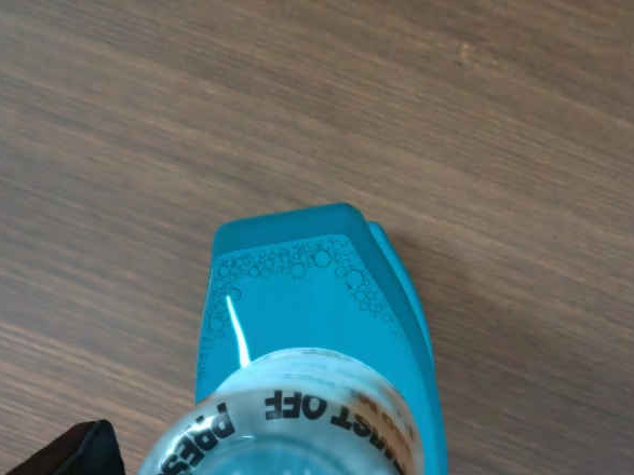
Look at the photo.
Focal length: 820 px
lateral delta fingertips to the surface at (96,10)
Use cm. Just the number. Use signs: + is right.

-9.7

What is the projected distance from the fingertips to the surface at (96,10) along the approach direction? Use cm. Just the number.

18.6

